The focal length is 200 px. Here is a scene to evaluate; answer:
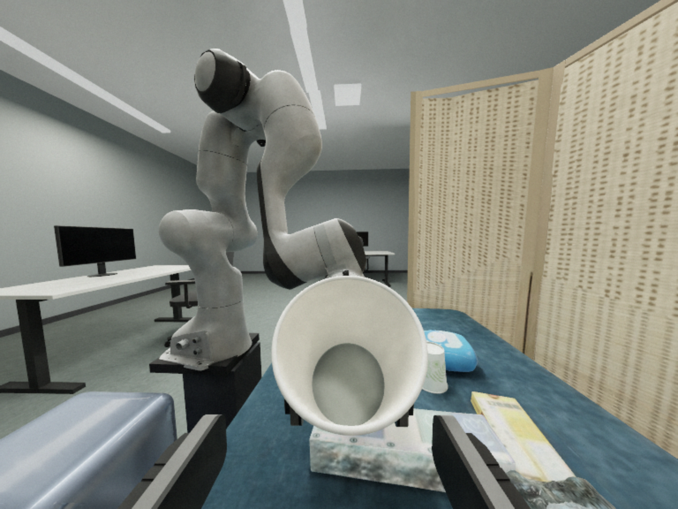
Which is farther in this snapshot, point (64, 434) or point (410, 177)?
point (410, 177)

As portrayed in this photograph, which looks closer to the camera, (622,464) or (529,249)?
(622,464)

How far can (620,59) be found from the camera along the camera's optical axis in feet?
1.968

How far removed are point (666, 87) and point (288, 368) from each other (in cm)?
112.6

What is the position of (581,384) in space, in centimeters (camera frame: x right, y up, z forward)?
(87.6, -47.1, 71.4)

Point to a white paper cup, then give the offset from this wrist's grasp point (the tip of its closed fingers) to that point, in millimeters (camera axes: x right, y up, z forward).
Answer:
(372, 374), offset (30, -17, 62)

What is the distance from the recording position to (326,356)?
6.26 inches

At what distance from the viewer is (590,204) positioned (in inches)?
26.41

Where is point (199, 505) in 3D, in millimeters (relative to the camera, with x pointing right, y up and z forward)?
(-47, -84, 66)

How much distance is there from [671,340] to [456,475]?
1.017 meters

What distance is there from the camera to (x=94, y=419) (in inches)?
13.19

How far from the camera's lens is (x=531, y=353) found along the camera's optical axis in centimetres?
84.4

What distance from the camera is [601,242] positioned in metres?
0.651

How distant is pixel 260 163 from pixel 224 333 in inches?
17.02

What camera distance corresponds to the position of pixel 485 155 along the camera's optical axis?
836 mm

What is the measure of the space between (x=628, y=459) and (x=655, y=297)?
22.80 inches

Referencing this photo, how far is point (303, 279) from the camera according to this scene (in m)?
0.355

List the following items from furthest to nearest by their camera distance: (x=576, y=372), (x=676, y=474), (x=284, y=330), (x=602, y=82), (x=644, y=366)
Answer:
(x=576, y=372) > (x=602, y=82) > (x=644, y=366) > (x=676, y=474) > (x=284, y=330)
